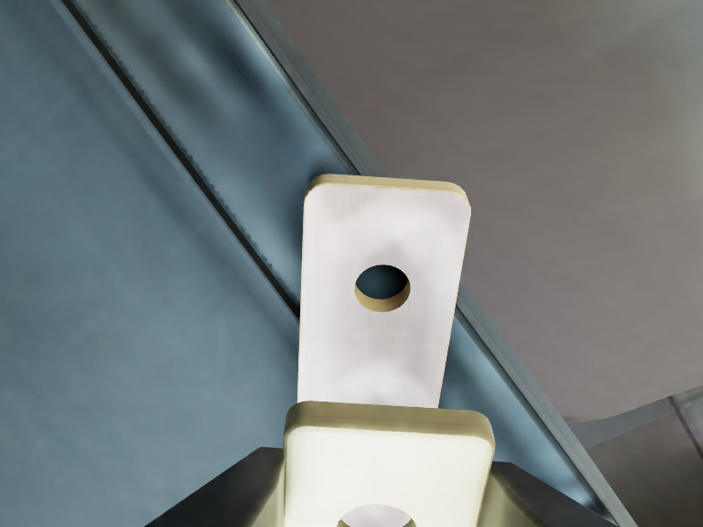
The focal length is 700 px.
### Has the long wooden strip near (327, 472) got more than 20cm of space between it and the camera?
no

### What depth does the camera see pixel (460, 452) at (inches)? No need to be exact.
Close to 4in.

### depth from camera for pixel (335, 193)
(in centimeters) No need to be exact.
Roughly 12cm.

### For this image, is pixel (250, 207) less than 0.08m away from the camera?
no

